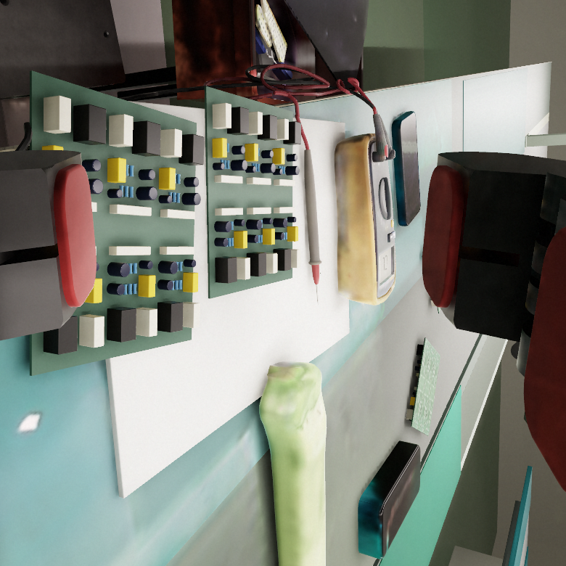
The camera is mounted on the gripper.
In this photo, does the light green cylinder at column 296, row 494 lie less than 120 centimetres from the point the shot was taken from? yes
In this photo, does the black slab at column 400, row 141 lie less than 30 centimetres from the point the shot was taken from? no
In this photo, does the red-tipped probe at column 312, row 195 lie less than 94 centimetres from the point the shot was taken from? yes
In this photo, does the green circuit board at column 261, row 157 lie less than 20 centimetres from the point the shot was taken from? no
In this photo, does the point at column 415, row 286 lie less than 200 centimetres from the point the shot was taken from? yes
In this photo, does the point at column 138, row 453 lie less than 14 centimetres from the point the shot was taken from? no
